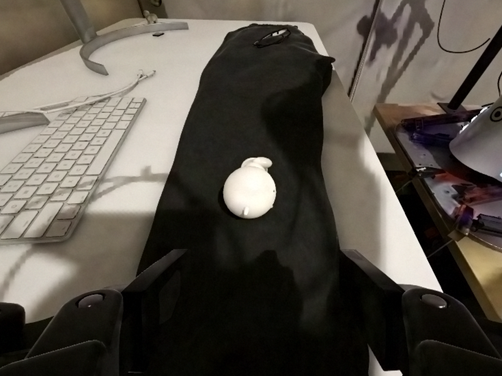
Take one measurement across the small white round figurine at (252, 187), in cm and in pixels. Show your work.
Actual size ≈ 4.4 cm
Opposite edges: (223, 192), (275, 184)
Size in pixels = sqrt((275 - 223)^2 + (192 - 184)^2) = 53 px
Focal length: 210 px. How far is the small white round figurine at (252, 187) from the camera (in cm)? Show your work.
Distance from the camera = focal length * actual size / size in pixels = 210 * 4.4 / 53 = 17.4 cm
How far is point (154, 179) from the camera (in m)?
0.26
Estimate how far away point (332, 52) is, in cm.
107.1
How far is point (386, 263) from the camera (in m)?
0.19
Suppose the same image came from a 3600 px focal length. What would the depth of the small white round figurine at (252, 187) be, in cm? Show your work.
Distance from the camera = focal length * actual size / size in pixels = 3600 * 4.4 / 53 = 298.9 cm
